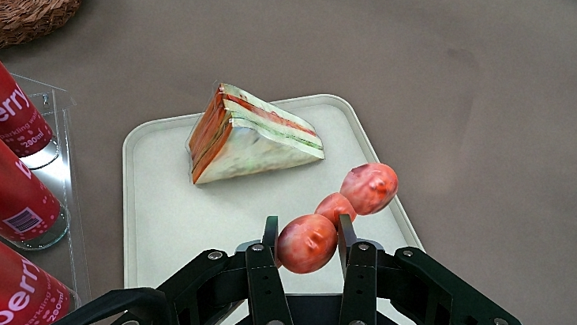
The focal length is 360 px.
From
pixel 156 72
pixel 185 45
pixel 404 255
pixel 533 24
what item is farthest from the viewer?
pixel 533 24

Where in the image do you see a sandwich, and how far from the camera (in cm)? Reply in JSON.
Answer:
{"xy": [218, 143], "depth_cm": 31.7}

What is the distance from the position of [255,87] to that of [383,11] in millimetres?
285

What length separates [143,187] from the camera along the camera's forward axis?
1.227 ft

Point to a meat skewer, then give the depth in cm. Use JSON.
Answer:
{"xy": [355, 194], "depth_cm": 21.4}

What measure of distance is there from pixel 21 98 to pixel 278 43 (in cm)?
32.3

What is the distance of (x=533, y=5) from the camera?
2.080 ft

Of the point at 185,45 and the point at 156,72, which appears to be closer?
the point at 156,72

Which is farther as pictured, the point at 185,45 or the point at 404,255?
the point at 185,45

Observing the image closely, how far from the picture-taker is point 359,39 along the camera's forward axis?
54.7cm

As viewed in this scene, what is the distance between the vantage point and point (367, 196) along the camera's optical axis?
211 mm

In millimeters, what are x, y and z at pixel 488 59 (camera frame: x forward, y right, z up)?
(535, 310, 159)

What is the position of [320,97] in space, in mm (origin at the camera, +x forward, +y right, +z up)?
(450, 42, 82)

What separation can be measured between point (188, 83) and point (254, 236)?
235 mm

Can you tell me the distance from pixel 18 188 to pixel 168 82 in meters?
0.235

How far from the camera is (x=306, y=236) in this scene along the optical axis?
193 millimetres

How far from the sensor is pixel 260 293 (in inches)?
4.99

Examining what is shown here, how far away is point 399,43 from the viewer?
54.7cm

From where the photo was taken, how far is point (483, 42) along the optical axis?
56.0cm
